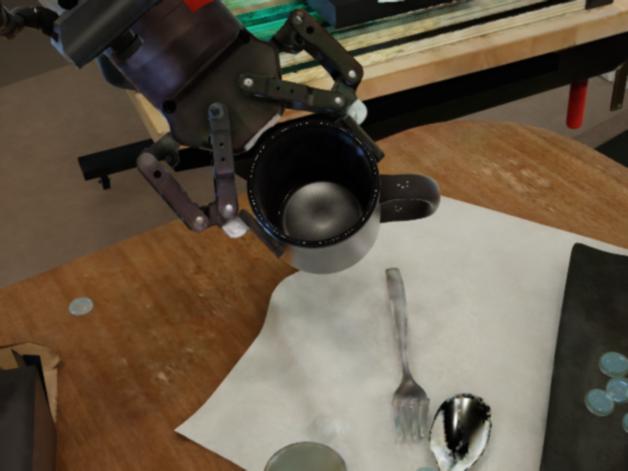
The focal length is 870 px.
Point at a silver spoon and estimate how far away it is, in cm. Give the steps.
Location: (457, 424)
Edges: (431, 426), (488, 440)
Span in the image = √((488 − 431)² + (440 − 426)²) = 59 px
Real span ≈ 3.8 cm
Depth = focal length × real span / span in the image = 870 × 3.8 / 59 = 56.0 cm
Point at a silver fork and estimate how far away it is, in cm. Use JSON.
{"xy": [406, 392], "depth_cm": 60.8}
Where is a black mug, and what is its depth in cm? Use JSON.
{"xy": [312, 178], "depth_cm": 62.9}
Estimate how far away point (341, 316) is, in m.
0.68
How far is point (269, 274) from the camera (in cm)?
72.6
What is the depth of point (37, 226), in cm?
213.6
